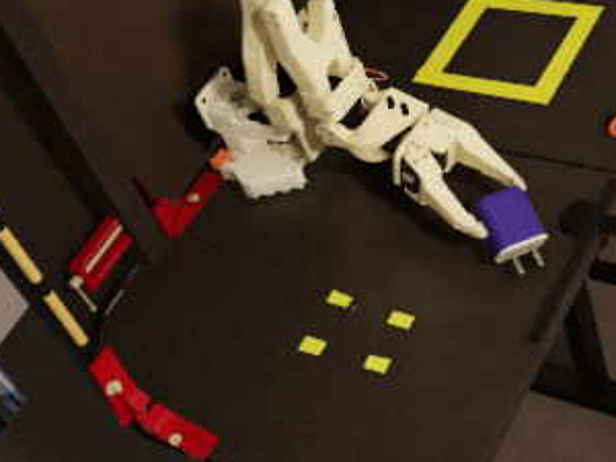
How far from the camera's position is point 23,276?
2.900 feet

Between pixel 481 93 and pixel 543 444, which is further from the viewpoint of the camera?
pixel 543 444

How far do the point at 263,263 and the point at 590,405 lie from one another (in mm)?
793

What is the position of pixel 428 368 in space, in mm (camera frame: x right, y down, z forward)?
(94, 107, 922)

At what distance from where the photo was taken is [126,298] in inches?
42.30

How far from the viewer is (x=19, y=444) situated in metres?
1.97

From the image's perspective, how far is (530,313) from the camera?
0.93 meters

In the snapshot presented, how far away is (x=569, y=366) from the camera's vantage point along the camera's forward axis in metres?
1.75

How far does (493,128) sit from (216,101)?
25.6cm

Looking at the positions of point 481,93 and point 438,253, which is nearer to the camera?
point 438,253

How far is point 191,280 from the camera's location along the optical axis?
1064 mm

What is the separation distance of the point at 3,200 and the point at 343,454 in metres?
0.36

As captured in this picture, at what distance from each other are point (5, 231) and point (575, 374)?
107.3 centimetres

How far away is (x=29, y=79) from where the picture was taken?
925 mm

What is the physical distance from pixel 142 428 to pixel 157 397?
33 mm

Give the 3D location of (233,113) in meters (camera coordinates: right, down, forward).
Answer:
(-0.069, -0.108, 1.082)

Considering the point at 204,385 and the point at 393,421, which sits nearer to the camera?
the point at 393,421

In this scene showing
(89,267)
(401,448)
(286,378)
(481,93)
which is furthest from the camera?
(481,93)

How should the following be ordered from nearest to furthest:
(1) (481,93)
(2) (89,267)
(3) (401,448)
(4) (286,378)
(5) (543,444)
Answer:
(3) (401,448)
(4) (286,378)
(2) (89,267)
(1) (481,93)
(5) (543,444)

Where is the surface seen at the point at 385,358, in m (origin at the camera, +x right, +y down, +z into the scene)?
(0.061, 0.101, 0.941)

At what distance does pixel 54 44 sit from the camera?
3.436 feet

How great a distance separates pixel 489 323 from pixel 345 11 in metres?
0.45

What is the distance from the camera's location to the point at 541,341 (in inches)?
35.54
